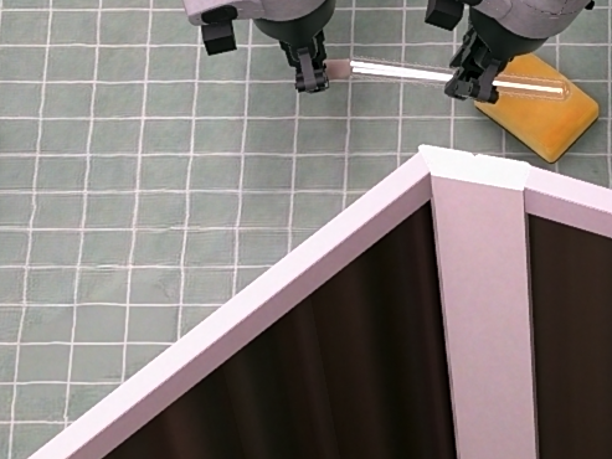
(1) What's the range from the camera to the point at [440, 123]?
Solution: 9.5 feet
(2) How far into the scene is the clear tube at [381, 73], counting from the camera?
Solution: 9.2 feet
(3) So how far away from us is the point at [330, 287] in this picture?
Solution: 5.7 feet
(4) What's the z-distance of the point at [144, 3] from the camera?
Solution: 9.8 feet
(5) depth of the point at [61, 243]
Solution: 9.4 feet
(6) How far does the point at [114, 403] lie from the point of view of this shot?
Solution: 5.4 feet
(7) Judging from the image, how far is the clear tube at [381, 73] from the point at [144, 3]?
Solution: 0.9 feet
